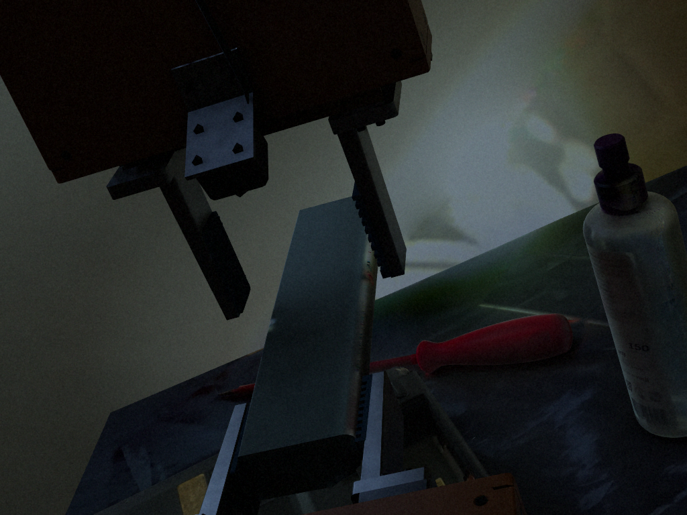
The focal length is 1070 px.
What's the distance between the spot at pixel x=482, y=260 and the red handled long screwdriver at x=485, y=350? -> 15.1 centimeters
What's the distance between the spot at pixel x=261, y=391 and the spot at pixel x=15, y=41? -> 16.3 centimeters
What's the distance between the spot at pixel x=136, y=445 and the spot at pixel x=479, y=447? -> 26.5 centimeters
